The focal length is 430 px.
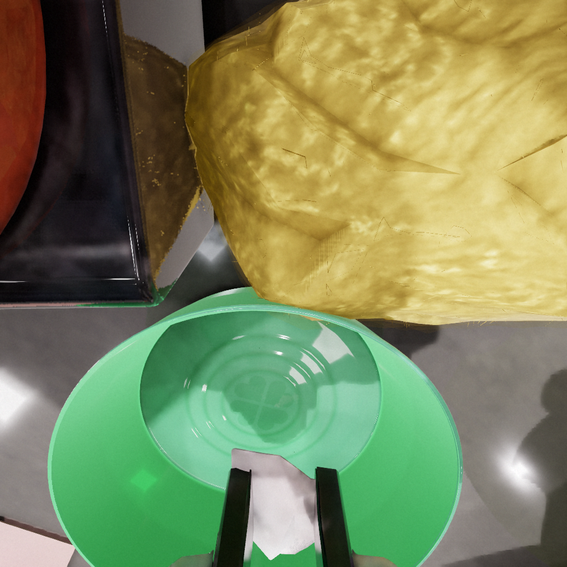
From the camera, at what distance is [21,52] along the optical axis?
0.166 ft

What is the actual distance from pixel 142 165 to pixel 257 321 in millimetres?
92

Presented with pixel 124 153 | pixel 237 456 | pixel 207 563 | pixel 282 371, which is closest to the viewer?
pixel 124 153

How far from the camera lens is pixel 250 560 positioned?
0.118m

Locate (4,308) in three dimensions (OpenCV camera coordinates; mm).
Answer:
(-51, 4, 77)

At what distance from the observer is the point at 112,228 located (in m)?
0.069

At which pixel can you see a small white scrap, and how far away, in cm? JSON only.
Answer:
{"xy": [273, 531], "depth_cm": 12.9}

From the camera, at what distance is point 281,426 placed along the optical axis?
16.8 centimetres

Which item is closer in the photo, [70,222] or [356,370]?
[70,222]

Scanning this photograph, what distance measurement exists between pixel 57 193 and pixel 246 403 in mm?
117

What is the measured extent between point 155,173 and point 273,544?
0.381 feet

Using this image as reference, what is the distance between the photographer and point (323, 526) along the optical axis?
0.106 m

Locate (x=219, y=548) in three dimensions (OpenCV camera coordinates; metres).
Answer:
(-0.015, 0.063, 0.100)

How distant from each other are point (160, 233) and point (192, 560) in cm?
7.8

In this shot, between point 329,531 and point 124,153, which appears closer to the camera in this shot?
point 124,153

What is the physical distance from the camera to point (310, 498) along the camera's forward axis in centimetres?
12.7

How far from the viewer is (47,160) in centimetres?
6.5

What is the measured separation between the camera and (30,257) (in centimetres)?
7.0
